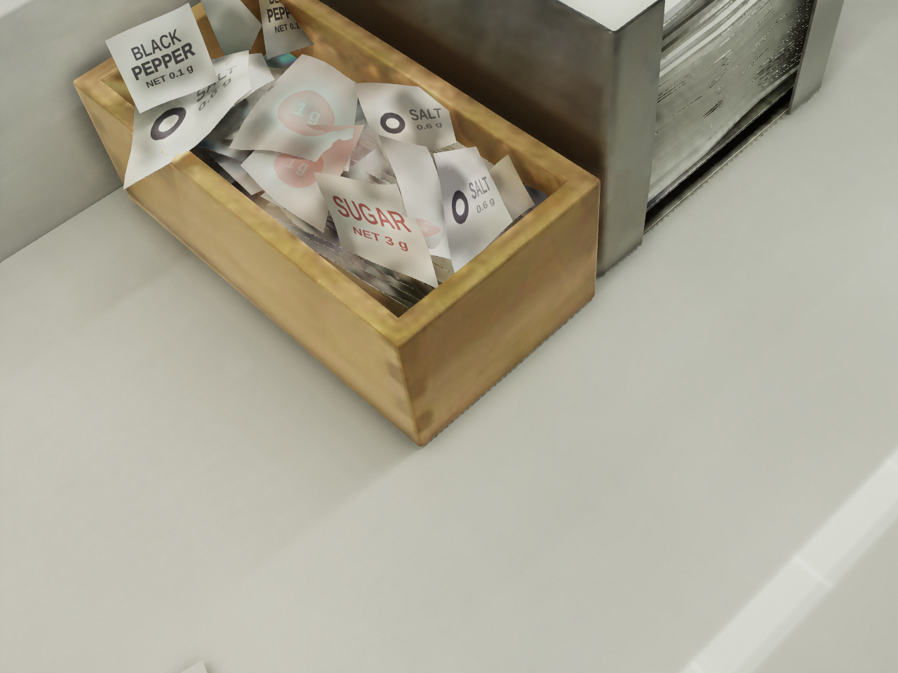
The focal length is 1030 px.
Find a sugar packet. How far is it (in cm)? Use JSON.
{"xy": [357, 210], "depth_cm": 33.3}
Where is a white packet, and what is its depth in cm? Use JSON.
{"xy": [323, 91], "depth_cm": 36.5}
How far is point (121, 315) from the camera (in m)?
0.394
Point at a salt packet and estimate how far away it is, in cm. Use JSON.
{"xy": [466, 221], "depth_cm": 32.7}
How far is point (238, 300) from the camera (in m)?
0.393
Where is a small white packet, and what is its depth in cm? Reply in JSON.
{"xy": [297, 179], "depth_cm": 34.9}
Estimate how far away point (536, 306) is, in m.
0.349
